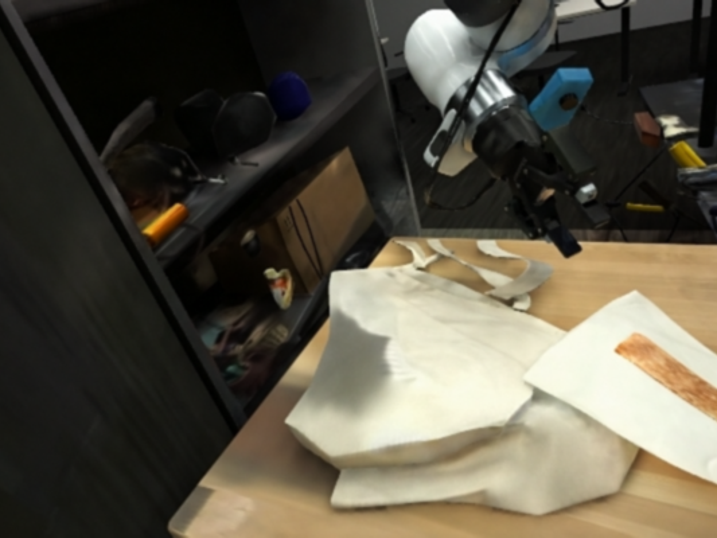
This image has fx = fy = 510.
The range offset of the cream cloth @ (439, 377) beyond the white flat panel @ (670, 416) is 79 mm.
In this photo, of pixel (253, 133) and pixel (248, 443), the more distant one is pixel (253, 133).
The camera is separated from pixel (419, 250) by 805 mm.
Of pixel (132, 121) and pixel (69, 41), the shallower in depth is pixel (132, 121).
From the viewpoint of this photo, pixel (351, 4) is 1385 mm away.
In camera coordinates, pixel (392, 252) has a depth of 900 mm.
